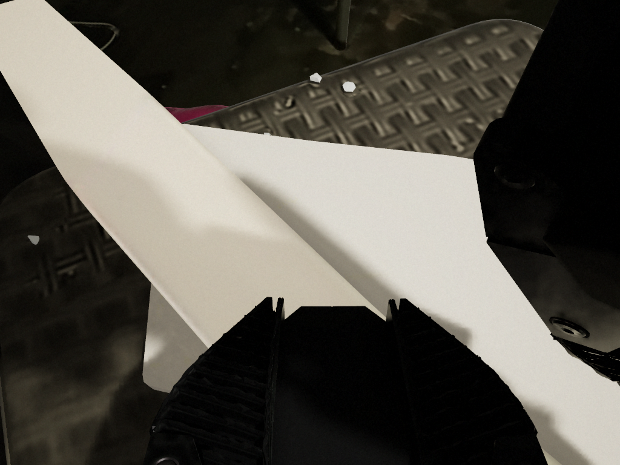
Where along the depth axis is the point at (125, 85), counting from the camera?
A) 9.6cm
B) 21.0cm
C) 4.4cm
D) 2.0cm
B
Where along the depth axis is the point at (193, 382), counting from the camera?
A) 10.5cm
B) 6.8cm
A
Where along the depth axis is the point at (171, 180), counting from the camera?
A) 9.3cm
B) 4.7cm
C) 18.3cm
C
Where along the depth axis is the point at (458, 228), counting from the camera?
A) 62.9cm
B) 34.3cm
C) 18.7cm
C
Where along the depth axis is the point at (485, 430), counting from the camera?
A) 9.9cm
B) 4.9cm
A
